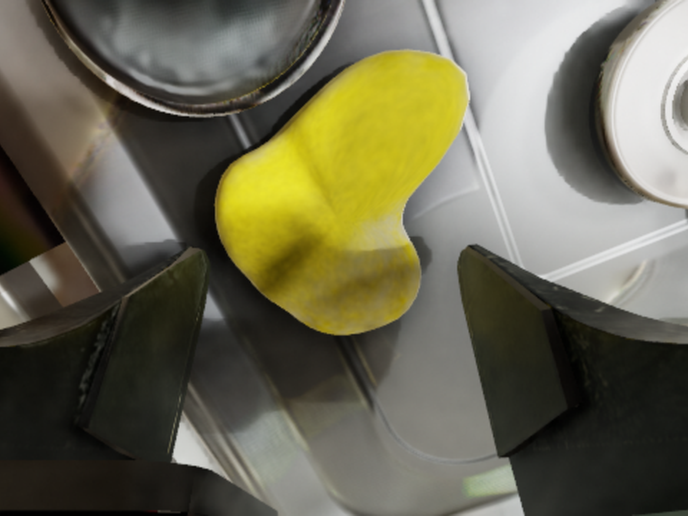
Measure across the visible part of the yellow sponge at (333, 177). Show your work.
Real span: about 8.8 cm
Edges: (296, 318), (366, 57)
Span in pixels = sqrt((366 - 296)^2 + (318 - 57)^2) = 270 px
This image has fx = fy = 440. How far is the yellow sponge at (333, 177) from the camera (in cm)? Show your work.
Distance from the camera = focal length * real span / span in pixels = 440 * 8.8 / 270 = 14.3 cm
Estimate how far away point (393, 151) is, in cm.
14.0
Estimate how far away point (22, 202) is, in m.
0.164
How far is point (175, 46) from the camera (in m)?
0.119
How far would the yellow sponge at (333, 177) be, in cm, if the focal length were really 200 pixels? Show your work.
Distance from the camera = focal length * real span / span in pixels = 200 * 8.8 / 270 = 6.5 cm
